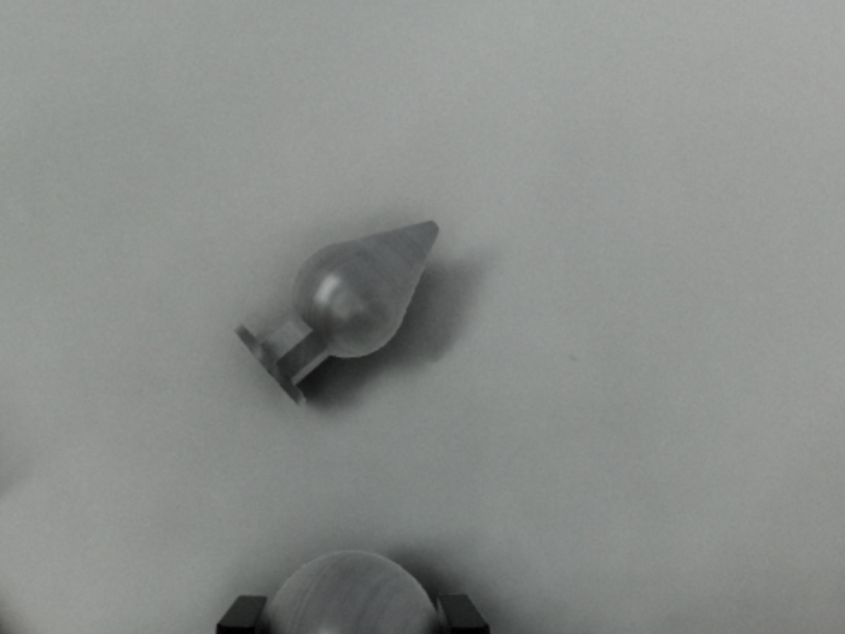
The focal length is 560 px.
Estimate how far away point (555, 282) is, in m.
0.181
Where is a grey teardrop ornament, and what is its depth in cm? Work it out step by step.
Location: (340, 313)
Edge pixels: (313, 253), (389, 341)
Size in pixels = √((389 − 313)² + (341 − 253)²) = 116 px
Physical size ≈ 3.1 cm
Depth = focal length × physical size ÷ size in pixels = 560 × 3.1 ÷ 116 = 15.0 cm
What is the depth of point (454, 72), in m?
0.219
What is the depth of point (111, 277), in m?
0.181
